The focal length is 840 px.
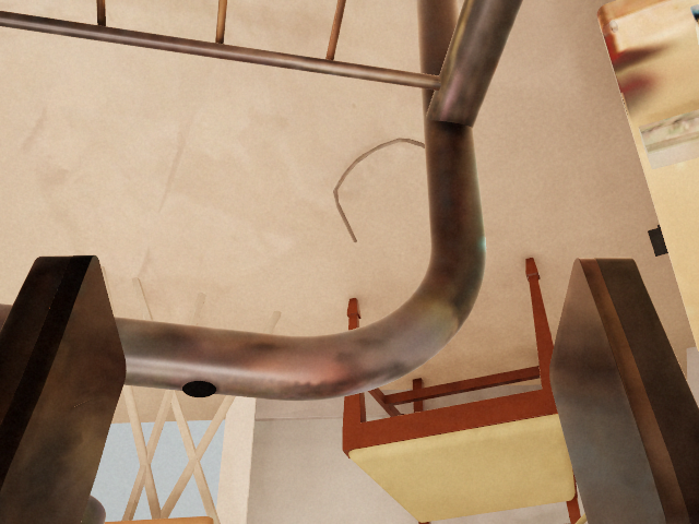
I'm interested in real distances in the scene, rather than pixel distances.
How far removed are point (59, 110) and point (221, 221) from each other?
423 millimetres

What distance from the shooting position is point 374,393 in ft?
6.72

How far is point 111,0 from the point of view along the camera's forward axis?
1454 mm

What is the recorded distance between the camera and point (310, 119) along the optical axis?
1.66 meters

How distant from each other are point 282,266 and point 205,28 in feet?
2.22

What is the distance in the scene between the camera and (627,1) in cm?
62.1

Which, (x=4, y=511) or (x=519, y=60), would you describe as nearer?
(x=4, y=511)

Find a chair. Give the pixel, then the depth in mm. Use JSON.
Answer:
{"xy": [480, 457], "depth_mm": 1821}

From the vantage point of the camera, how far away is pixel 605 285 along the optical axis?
94mm

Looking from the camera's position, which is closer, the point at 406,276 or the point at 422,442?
the point at 422,442

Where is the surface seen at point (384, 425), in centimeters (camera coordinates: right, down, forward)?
(7.7, 35.6, 183.8)

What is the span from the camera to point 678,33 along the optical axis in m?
0.62

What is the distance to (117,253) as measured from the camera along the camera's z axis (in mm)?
1975

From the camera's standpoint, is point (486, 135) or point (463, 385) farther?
point (463, 385)

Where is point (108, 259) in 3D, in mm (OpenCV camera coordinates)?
(-568, -6, 1990)

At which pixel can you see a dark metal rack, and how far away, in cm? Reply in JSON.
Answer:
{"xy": [452, 76], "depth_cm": 22.6}

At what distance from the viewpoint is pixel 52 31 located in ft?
0.71

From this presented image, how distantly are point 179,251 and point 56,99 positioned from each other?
482mm

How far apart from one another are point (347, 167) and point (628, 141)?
0.57 meters
